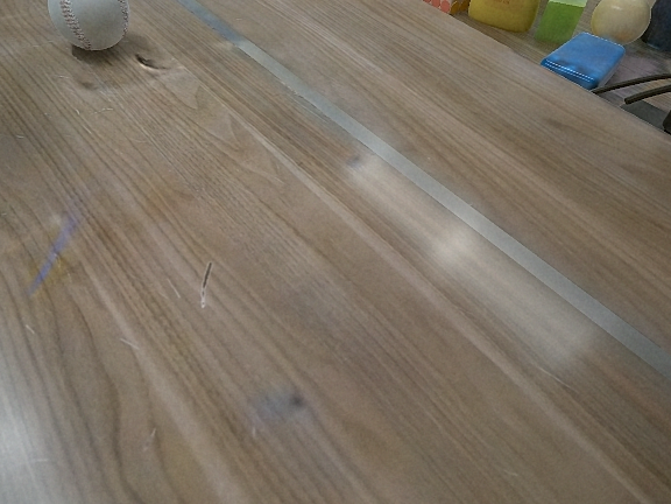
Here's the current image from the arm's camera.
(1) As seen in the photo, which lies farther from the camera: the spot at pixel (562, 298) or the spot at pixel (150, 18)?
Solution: spot at pixel (150, 18)
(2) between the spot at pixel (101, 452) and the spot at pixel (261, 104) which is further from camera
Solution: spot at pixel (261, 104)
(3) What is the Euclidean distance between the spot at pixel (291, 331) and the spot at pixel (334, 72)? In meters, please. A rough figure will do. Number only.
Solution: 0.32
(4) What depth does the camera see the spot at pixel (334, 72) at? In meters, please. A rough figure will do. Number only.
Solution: 0.57
